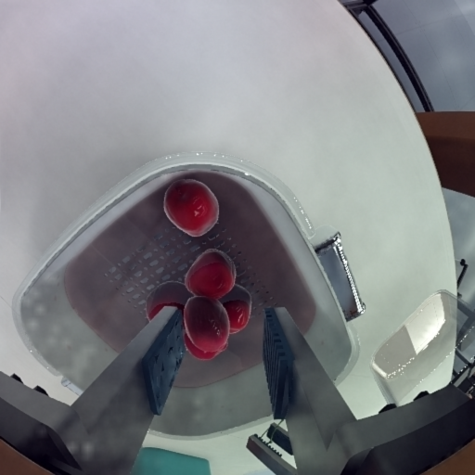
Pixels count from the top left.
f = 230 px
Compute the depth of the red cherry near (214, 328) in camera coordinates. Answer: It's 11cm away.
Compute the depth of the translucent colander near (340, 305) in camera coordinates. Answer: It's 9cm away.
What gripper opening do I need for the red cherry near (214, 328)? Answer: I'd say 2cm.
